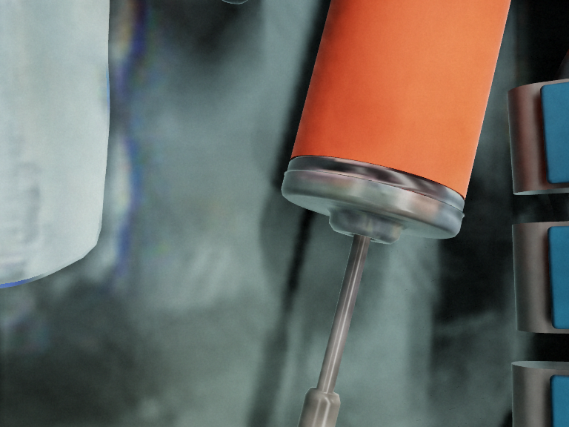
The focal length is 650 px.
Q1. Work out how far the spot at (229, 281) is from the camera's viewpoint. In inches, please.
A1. Depth: 5.6 in.

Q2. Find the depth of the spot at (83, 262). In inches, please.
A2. 4.8 in or so.

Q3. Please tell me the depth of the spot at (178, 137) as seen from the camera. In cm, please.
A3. Estimated at 13.2 cm.

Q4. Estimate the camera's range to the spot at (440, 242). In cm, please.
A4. 17.9 cm, roughly.

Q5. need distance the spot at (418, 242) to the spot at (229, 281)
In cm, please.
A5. Just about 5.8 cm.

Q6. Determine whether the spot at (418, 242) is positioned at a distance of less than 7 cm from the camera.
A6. No

